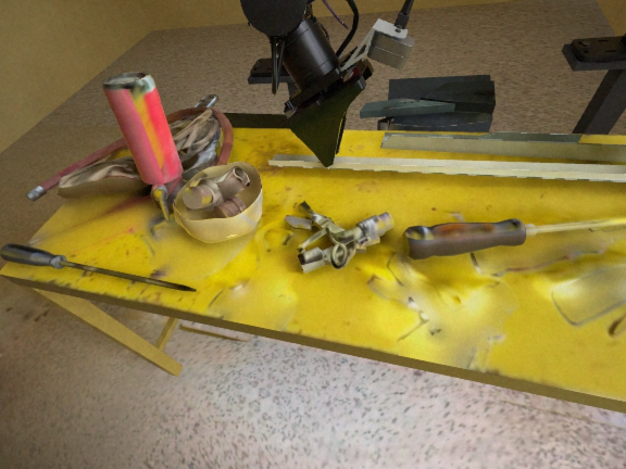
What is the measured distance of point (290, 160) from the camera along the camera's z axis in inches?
18.58

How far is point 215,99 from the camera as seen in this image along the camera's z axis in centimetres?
64.5

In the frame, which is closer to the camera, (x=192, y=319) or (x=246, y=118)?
(x=192, y=319)

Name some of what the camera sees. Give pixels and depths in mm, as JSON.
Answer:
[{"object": "metal fitting", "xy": [374, 228], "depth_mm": 378}, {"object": "black handled screwdriver", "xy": [14, 254], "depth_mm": 424}, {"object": "long pale metal strip", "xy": [540, 172], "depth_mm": 383}, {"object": "beige rag", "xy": [109, 179], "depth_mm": 464}, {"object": "grey metal rail", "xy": [471, 144], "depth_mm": 460}, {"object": "dark-handled screwdriver", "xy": [453, 239], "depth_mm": 344}]

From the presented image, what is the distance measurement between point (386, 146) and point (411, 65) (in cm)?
151.9

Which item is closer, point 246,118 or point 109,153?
point 109,153

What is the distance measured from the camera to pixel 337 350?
13.46 inches

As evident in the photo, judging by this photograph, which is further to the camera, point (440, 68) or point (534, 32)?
point (534, 32)

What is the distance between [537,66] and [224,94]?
1603 mm

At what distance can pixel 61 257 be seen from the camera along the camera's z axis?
42.2cm

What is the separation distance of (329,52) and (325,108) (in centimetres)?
5.9

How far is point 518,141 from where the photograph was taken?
0.438 metres

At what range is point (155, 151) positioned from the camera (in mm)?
412

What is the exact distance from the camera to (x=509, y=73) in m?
1.569

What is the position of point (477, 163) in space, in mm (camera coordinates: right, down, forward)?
(209, -91, 418)

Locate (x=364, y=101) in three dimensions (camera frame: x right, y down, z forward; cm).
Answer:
(24.9, -65.4, 158.2)

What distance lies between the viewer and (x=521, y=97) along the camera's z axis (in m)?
1.440

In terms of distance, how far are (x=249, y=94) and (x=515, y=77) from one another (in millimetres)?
1332
